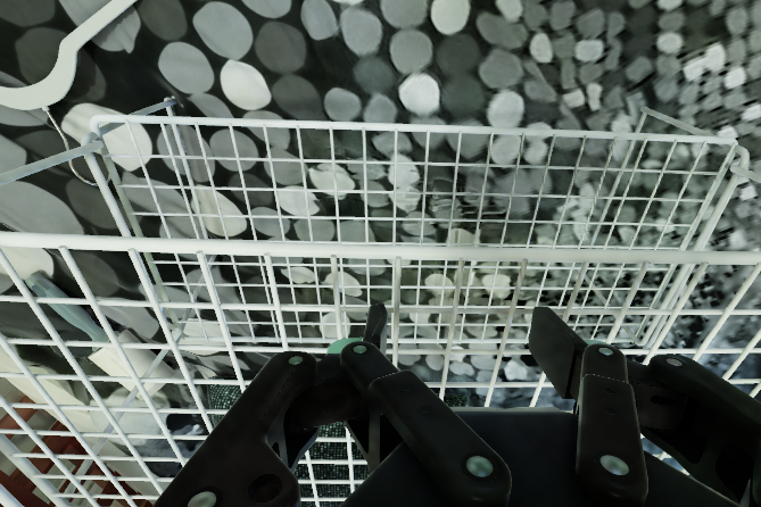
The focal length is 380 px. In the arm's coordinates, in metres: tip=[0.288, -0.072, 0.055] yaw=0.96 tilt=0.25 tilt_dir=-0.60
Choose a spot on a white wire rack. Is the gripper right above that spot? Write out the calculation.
White wire rack: at (117, 118)
Where the gripper would land: (455, 314)
Offset right in the image ≈ -0.250 m
Offset up in the image ≈ 0.040 m
Image right, in the arm's axes = (cos(yaw), sin(yaw)) = (cos(0.96), sin(0.96)) = (0.574, 0.819)
Image up, in the arm's axes = (-sin(yaw), cos(yaw)) = (-0.819, 0.574)
Move = offset right × image right + offset up × image up = -0.250 × (0.574, 0.819) + 0.040 × (-0.819, 0.574) = (-0.176, -0.182) m
Target = tip + move = (0.288, -0.072) + (-0.176, -0.182) = (0.112, -0.254) m
Length of the move = √((-0.176)² + (-0.182)²) = 0.253 m
Lined up (within 0.02 m)? 0.253 ≥ 0.02, so no
